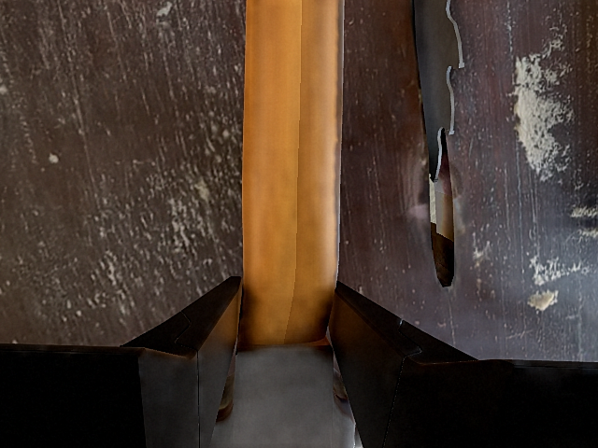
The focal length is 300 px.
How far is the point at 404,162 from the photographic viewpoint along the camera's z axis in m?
0.219

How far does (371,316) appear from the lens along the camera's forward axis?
0.080 metres

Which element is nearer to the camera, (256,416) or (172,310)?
(256,416)

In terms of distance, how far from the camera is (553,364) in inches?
1.61

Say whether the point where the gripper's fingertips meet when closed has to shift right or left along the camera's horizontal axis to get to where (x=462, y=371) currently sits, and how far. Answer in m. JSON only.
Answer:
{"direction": "right", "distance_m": 0.033}

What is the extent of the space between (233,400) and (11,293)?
21.4 centimetres

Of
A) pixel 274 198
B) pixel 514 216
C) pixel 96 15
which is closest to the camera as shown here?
pixel 274 198

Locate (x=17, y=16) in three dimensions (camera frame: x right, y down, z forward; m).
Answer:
(-0.182, -0.134, 0.178)

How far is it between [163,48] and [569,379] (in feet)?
0.782

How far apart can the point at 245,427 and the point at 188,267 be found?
13.8 cm

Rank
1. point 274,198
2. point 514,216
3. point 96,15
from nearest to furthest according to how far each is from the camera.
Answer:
point 274,198 → point 96,15 → point 514,216

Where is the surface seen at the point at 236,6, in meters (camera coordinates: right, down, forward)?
(-0.042, -0.144, 0.193)

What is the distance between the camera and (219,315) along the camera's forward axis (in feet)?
0.238

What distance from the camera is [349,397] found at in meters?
0.086

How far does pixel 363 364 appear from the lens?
78 millimetres

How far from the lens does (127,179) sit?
198 mm

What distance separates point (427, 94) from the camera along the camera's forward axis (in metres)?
0.219

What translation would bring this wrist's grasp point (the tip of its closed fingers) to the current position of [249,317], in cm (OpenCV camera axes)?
(-0.8, 0.5, -1.6)

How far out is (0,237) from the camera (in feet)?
0.634

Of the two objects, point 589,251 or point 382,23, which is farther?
point 589,251

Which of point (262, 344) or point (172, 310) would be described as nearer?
point (262, 344)

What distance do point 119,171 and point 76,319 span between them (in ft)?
0.374

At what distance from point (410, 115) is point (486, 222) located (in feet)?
0.321

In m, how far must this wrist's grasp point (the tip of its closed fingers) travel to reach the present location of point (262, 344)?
0.021

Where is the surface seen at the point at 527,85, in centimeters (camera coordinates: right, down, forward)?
(15.9, -9.7, 22.1)

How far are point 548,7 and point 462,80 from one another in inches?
2.94

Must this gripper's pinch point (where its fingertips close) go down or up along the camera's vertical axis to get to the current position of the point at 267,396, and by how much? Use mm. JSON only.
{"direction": "down", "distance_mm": 29}
